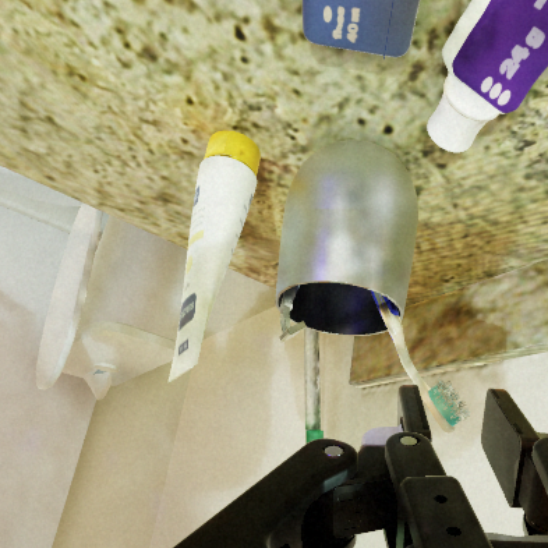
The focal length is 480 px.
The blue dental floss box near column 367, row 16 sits 9.1 inches from the camera.
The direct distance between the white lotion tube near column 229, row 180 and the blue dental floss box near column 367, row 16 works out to 4.9 inches.
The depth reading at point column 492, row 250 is 15.5 inches.
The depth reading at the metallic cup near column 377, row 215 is 10.8 inches.
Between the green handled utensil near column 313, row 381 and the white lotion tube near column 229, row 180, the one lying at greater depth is the green handled utensil.
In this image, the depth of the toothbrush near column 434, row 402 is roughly 9.7 inches.
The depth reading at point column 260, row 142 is 13.5 inches.
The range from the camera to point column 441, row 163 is 12.7 inches.
